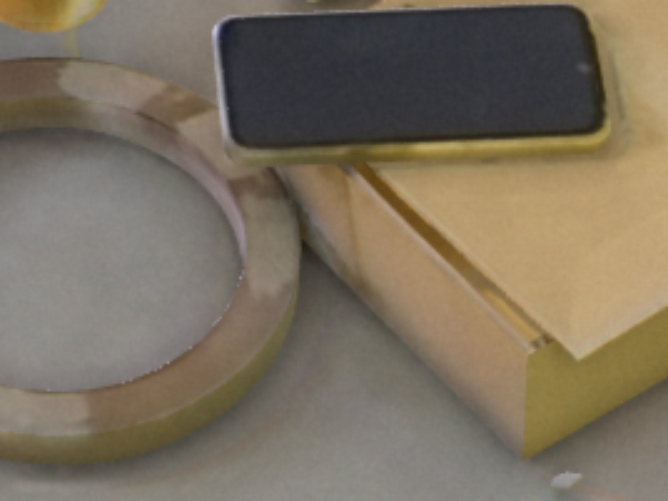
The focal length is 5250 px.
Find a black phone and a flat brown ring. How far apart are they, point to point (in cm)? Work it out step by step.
Black phone: pixel (497, 81), depth ≈ 223.0 cm
Flat brown ring: pixel (128, 95), depth ≈ 229.9 cm
Difference in the image plane ≈ 15.5 cm
Depth difference = 229.9 − 223.0 = 6.9 cm
Straight-line distance = √(difference in the image plane² + depth difference²) = √(15.5² + 6.9²) = 17.0 cm
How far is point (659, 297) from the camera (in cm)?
216.3
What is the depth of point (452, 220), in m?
2.191
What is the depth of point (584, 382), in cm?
218.4
